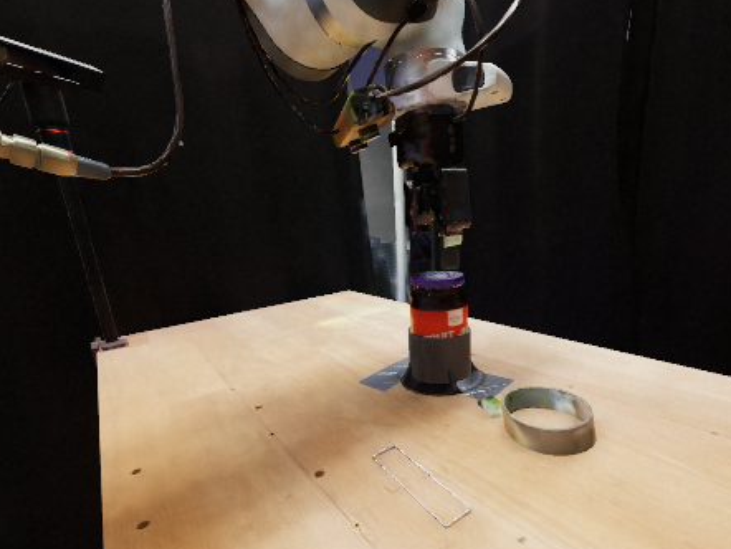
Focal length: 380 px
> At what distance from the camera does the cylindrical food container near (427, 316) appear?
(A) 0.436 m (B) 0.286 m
A
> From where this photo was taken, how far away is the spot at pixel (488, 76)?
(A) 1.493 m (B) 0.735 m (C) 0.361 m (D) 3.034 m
C
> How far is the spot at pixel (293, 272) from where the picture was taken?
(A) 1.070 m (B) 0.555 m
A
